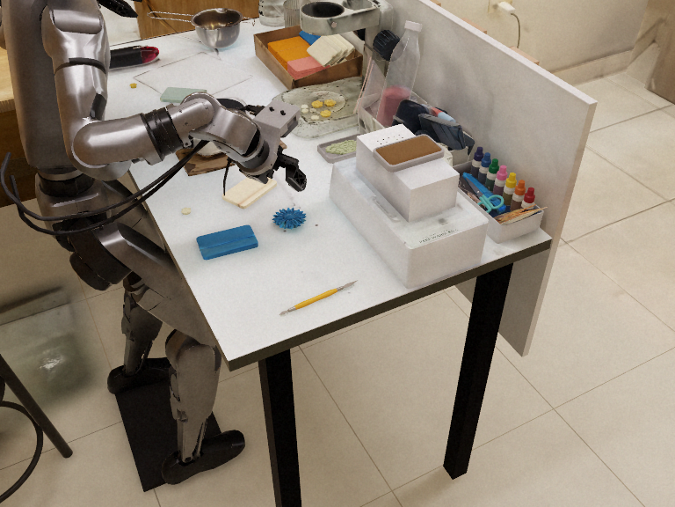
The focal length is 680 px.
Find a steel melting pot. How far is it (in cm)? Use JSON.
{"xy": [214, 23], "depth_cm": 168.9}
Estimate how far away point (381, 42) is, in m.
1.307
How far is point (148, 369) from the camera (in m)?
1.769
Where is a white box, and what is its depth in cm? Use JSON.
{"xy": [416, 184], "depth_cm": 97.6}
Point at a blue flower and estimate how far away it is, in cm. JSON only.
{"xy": [290, 220], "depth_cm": 112.6}
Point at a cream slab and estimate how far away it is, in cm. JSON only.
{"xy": [322, 53], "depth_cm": 152.4}
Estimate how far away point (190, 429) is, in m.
1.508
